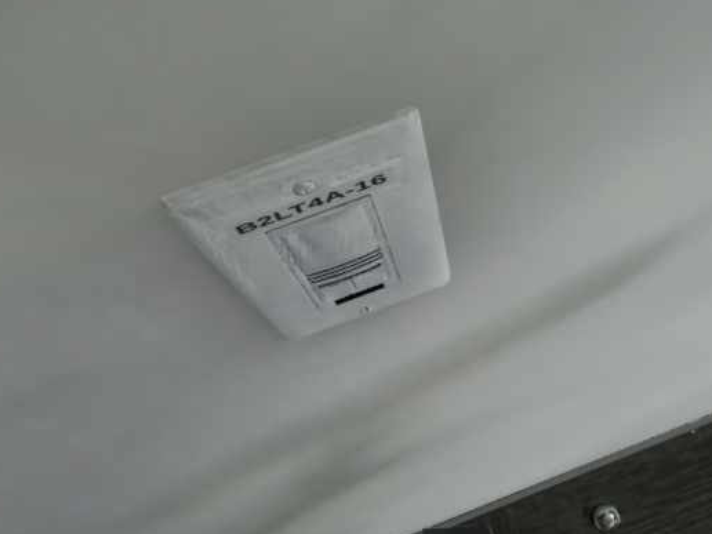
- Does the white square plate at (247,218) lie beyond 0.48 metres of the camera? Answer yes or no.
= no
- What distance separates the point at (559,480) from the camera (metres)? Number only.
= 1.150
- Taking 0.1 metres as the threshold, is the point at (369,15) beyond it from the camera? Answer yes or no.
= yes
